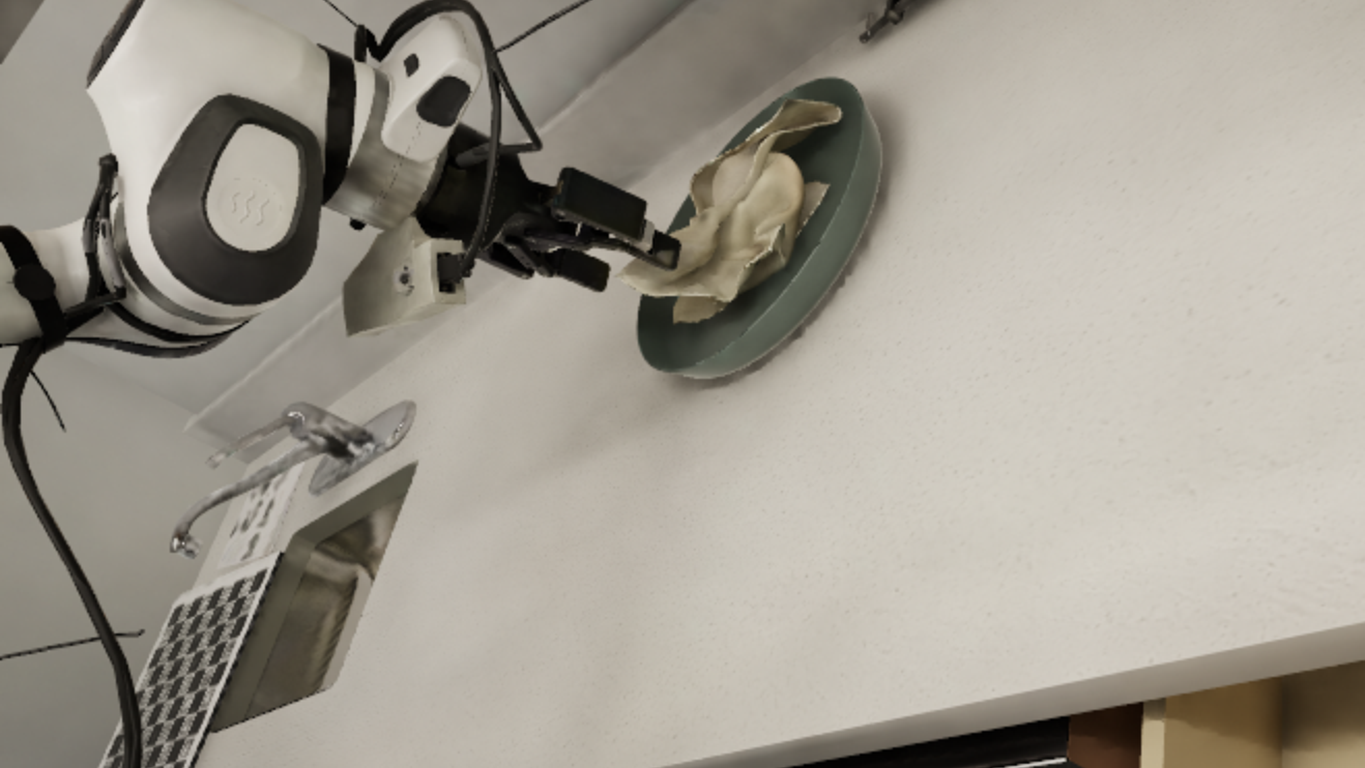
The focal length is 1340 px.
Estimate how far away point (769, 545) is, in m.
0.818
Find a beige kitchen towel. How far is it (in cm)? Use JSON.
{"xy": [761, 189], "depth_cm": 94.6}
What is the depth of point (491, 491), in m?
1.201
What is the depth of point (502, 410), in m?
1.279
